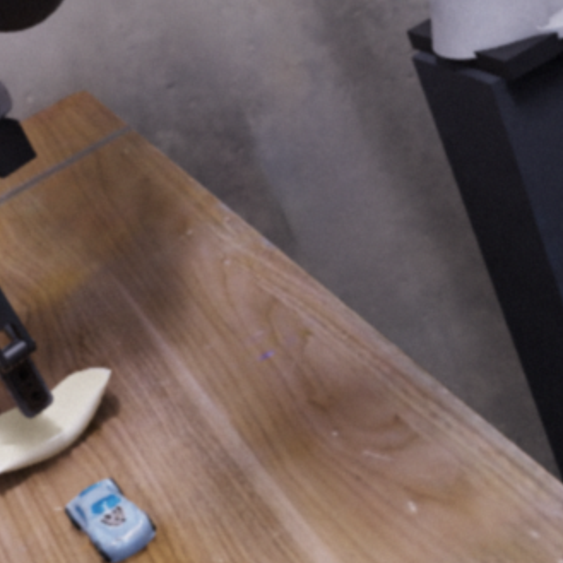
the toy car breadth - 31 mm.
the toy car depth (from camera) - 733 mm.
